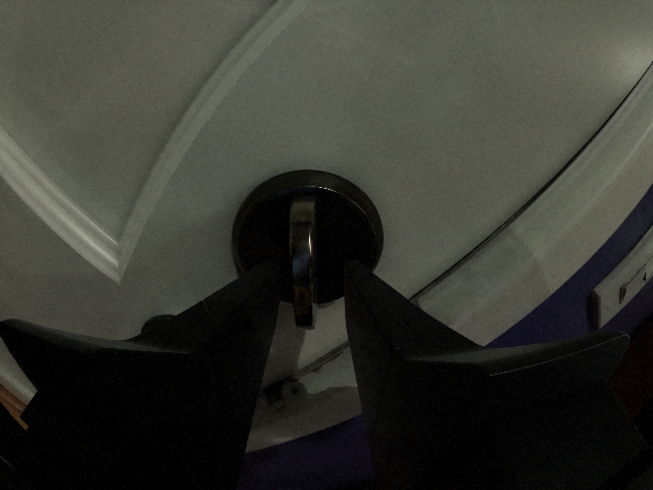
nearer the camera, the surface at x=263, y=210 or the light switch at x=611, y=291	the surface at x=263, y=210
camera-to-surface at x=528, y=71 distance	7.7 centimeters
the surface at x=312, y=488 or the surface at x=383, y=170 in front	the surface at x=383, y=170
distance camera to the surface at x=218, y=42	8.5 centimeters
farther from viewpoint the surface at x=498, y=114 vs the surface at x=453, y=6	the surface at x=498, y=114
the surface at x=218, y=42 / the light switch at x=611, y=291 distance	30.0 centimeters
